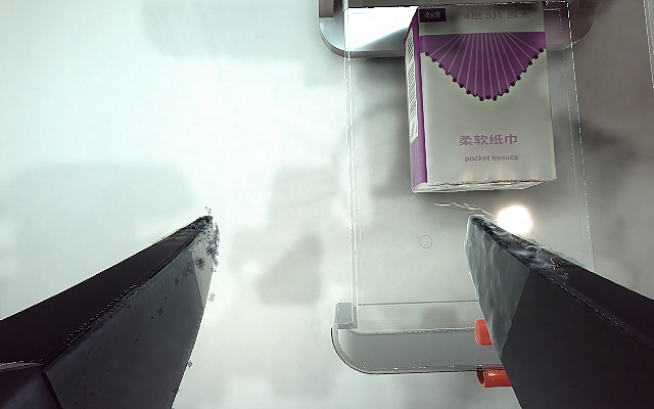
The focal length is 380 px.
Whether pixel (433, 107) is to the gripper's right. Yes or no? Yes
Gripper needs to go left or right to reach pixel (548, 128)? Pixel (548, 128)? right.
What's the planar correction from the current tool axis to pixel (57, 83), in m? It's 0.140 meters left and 0.017 meters up.
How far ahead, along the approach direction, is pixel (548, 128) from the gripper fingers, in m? 0.062 meters along the approach axis.
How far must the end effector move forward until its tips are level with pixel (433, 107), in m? 0.065 meters along the approach axis.
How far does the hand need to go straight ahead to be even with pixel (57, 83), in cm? About 11.2 centimeters along the axis.
